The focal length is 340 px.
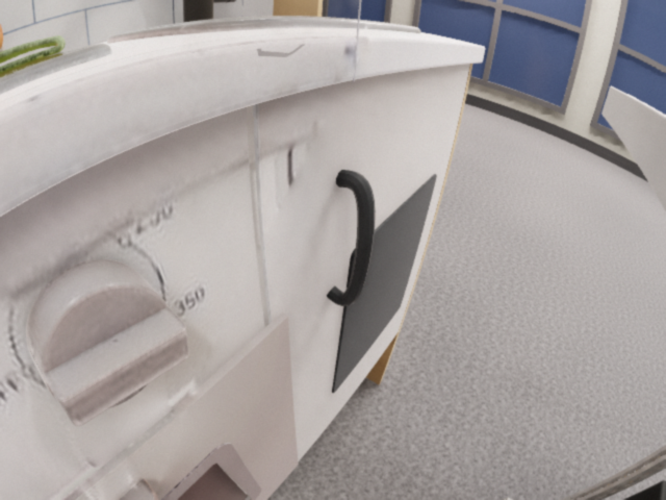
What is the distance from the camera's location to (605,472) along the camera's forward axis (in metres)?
0.473

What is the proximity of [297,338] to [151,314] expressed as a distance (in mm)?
133

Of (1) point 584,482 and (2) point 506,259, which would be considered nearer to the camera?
(1) point 584,482

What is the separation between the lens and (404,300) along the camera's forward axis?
18.48 inches

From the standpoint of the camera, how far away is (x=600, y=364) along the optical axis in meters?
0.709

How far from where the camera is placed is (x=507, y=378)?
69.3cm

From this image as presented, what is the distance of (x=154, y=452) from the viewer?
11.5 cm

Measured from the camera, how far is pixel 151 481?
11.9 centimetres

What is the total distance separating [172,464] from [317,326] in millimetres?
129

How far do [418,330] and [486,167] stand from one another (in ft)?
3.970

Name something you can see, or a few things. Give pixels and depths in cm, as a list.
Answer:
- oven knob (88,371): 5.9 cm

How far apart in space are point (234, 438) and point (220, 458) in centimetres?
1.7

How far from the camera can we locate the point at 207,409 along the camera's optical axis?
14.0 cm

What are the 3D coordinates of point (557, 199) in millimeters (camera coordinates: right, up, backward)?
(1137, 256, -1449)

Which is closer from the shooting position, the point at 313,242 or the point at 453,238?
the point at 313,242

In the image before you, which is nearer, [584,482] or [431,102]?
[431,102]

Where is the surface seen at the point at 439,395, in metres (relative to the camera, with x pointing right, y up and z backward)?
(0.231, -0.314, -0.663)

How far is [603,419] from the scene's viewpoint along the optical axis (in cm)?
58.0
